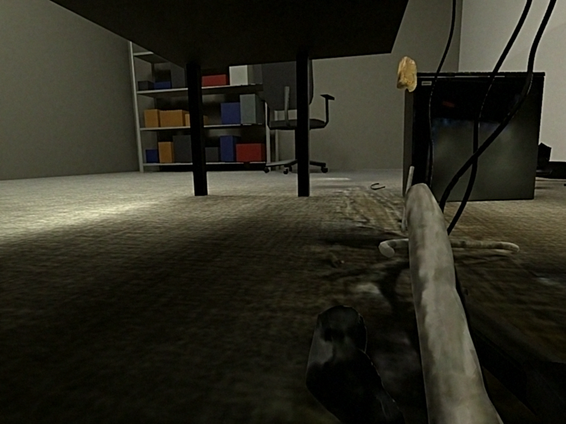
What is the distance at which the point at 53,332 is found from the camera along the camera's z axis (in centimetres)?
28.1

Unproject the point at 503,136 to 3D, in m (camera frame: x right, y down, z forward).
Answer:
(0.655, -0.226, 0.980)

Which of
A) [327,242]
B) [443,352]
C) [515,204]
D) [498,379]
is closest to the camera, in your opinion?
[443,352]

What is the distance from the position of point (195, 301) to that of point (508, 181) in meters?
1.039

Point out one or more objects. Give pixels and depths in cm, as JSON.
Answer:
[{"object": "black box", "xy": [472, 74], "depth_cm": 94.9}, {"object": "long grey rod", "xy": [438, 301], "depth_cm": 16.7}]

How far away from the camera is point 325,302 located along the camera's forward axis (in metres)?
0.330

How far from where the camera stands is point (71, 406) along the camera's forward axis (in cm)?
19.6

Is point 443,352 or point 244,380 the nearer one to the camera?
point 443,352

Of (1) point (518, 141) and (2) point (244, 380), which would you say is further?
(1) point (518, 141)

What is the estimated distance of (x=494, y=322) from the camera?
213 millimetres

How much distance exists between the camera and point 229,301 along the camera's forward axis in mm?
335

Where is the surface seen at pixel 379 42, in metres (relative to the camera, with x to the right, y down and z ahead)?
(0.305, -0.537, 1.042)

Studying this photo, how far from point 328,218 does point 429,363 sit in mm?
630

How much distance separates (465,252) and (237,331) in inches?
14.79

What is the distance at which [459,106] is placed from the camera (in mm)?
957

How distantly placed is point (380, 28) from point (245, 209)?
0.637 m

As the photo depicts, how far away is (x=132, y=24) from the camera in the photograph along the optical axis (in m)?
0.866

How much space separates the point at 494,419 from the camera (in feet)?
0.441
